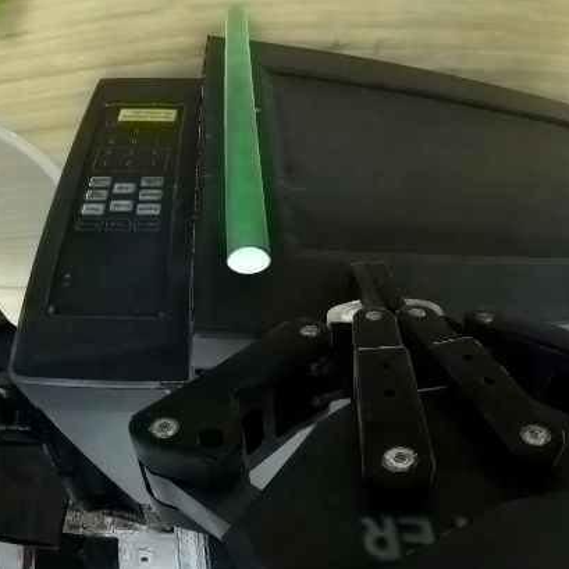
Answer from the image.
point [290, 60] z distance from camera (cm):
29.3
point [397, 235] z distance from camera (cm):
21.1
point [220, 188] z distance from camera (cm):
20.3
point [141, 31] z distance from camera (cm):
29.9
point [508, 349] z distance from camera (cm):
12.4
